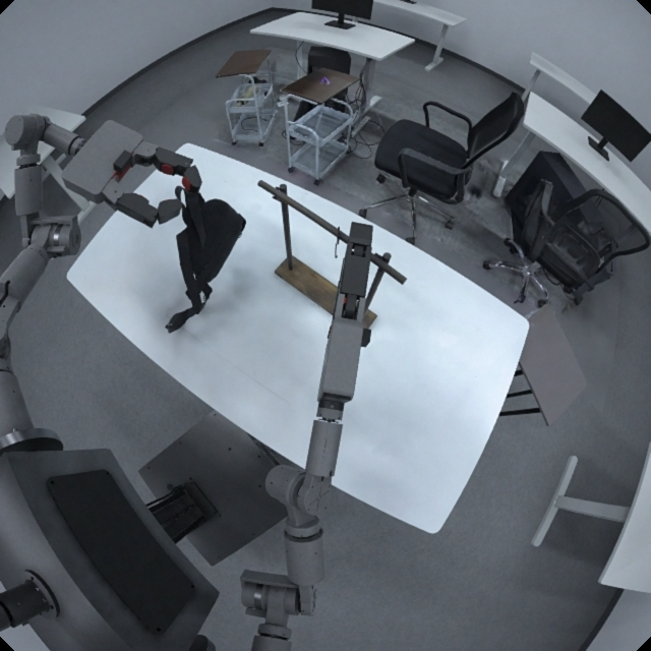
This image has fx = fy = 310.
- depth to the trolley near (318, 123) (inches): 69.9
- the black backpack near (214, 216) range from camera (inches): 27.3
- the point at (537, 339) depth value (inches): 39.8
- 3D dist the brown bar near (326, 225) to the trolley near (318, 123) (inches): 65.3
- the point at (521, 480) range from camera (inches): 58.2
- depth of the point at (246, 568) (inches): 50.6
